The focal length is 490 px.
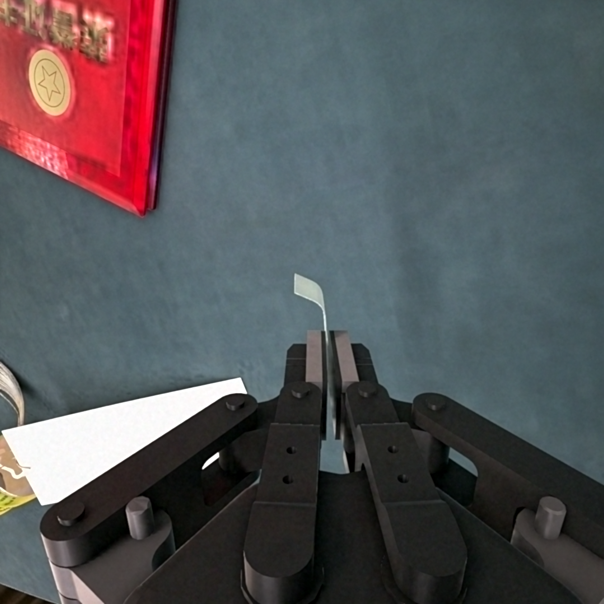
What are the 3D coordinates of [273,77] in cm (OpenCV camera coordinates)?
(-1.4, -10.7, 23.3)

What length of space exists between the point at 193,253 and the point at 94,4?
0.453 ft

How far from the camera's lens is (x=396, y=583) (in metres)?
0.086

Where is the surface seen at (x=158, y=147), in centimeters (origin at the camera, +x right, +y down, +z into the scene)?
(-8.0, -8.6, 27.3)

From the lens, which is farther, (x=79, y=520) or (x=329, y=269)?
(x=329, y=269)

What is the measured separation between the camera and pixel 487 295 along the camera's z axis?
226 mm

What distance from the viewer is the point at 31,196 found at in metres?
0.341

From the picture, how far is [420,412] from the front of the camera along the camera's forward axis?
131mm

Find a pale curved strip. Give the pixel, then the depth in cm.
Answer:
(309,289), 17.1 cm

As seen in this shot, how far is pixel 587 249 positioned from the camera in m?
0.201

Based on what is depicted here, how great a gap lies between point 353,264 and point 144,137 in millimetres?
136

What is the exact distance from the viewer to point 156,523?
0.350 ft

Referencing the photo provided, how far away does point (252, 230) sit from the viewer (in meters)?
0.270

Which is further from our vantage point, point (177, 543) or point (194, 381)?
point (194, 381)

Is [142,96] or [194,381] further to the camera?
[194,381]

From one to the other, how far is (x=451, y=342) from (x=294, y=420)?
0.452ft

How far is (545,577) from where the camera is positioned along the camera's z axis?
0.088 meters

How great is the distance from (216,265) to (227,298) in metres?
0.021
